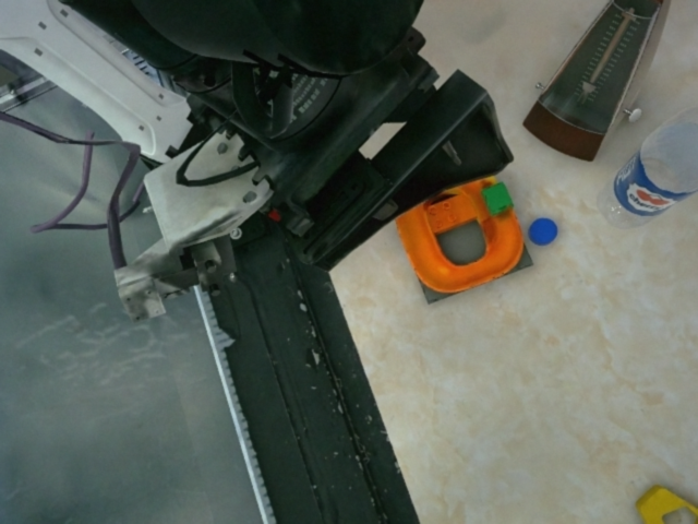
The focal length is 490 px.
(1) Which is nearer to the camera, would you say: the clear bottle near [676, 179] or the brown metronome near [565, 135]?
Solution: the clear bottle
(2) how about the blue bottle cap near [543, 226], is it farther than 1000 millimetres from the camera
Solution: no
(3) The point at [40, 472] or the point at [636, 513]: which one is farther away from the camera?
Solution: the point at [40, 472]
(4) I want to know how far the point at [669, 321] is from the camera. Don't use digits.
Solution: five hundred twenty-seven millimetres
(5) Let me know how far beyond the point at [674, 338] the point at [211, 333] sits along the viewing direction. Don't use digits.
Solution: one hundred millimetres
